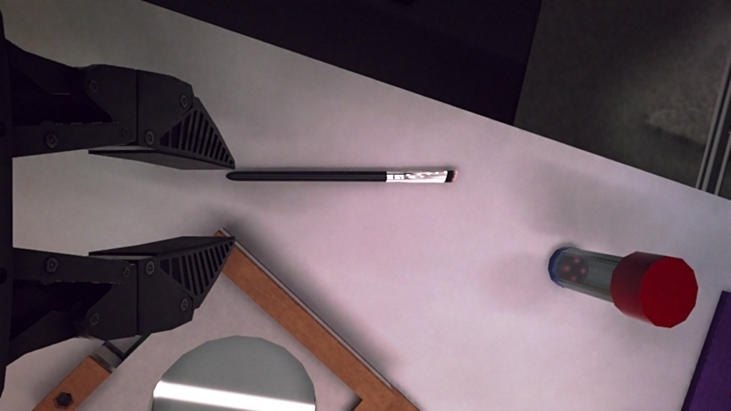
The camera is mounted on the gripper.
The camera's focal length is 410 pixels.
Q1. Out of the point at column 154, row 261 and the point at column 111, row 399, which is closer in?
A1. point at column 154, row 261

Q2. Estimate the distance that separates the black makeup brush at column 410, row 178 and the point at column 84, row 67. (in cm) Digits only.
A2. 19.2

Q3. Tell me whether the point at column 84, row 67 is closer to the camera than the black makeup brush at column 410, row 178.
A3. Yep.

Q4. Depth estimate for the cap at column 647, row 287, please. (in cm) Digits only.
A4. 22.0

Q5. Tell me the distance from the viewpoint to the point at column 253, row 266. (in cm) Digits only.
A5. 23.0

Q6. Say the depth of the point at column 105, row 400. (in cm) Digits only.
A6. 22.2

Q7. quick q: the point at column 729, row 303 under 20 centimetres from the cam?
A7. Nope.

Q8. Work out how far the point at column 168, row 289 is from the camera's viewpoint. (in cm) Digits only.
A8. 14.4

